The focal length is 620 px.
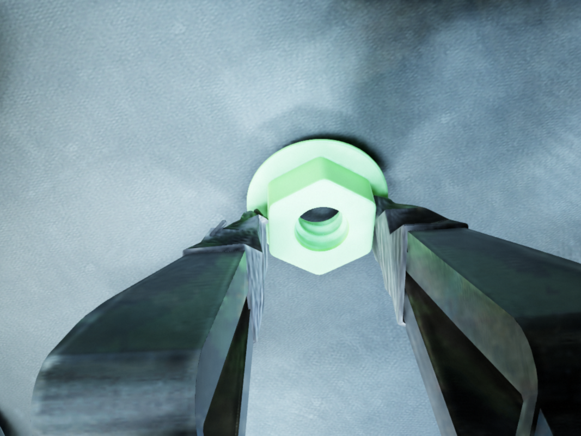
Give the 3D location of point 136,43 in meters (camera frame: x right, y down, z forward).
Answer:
(-0.033, -0.038, 0.135)

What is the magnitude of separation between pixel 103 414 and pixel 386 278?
8.2cm

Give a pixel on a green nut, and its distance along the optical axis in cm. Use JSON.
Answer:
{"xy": [334, 244], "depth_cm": 14.7}

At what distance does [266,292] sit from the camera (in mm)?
182

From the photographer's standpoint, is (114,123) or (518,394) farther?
(114,123)

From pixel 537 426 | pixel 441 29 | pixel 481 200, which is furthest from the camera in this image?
pixel 481 200

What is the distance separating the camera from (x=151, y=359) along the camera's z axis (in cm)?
7.5

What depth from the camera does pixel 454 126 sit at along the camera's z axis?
0.152 metres

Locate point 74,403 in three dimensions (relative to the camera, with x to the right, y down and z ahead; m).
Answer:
(-0.025, 0.022, 0.072)

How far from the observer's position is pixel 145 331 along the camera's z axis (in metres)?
0.082

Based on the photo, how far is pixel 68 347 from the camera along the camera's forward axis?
7.8 centimetres

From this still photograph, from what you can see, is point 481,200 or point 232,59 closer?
point 232,59

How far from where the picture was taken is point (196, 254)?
0.386 feet

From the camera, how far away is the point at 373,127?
0.151m

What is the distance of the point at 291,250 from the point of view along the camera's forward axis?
146 mm

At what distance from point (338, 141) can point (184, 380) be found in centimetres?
8.2

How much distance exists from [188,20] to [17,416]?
6.04 inches

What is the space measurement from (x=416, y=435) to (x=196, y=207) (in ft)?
0.423
